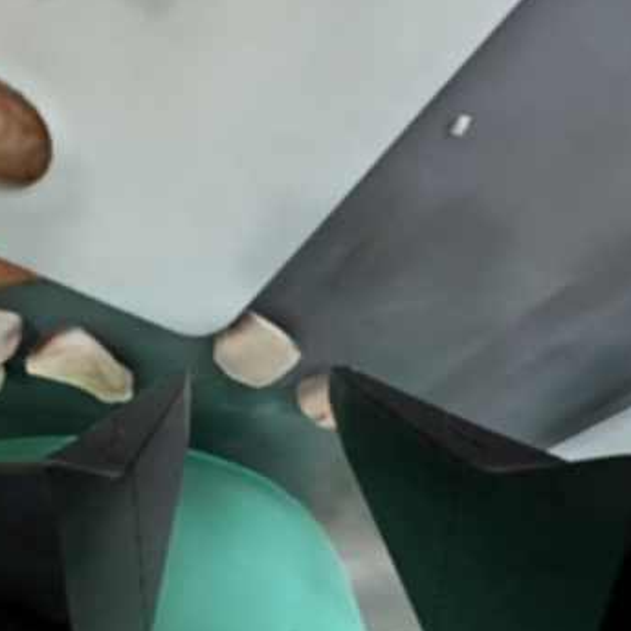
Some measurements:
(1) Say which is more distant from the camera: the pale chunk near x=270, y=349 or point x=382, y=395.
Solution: The pale chunk near x=270, y=349
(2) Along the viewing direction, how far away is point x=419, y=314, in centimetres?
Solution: Around 15 cm
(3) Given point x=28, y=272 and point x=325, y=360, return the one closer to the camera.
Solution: Point x=28, y=272
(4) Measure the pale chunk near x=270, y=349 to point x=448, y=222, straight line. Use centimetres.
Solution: Around 6 cm
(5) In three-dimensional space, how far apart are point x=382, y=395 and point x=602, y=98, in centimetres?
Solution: Around 8 cm
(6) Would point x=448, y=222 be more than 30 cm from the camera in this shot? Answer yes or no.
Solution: No
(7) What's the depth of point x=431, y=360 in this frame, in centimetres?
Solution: Around 16 cm
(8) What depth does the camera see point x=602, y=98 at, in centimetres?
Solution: Around 11 cm
